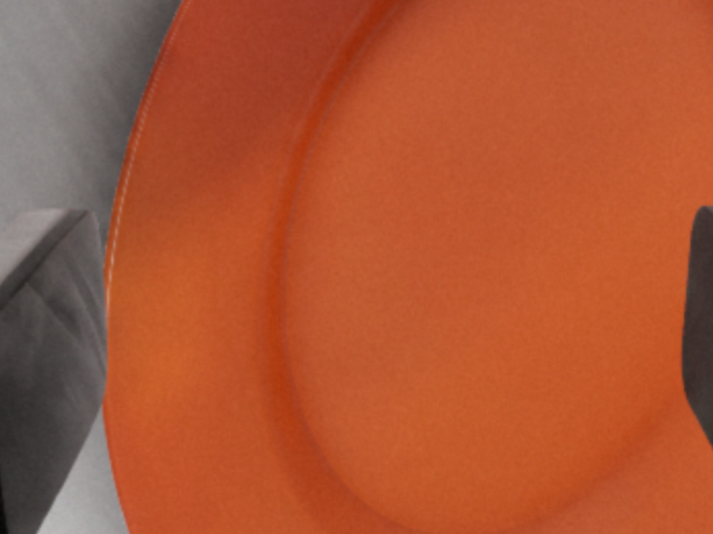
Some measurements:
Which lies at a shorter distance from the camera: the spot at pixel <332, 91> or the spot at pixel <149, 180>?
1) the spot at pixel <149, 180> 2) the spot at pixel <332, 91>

1

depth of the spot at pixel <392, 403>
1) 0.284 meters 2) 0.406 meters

1

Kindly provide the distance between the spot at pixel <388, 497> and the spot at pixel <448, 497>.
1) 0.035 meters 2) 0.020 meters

2

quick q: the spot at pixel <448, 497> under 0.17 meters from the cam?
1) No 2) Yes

1

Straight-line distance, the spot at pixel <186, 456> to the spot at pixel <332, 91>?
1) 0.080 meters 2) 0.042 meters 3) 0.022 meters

1

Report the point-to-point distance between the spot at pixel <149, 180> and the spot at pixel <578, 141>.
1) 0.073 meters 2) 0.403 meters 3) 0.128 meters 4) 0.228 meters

3

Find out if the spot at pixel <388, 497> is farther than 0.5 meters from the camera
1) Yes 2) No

2

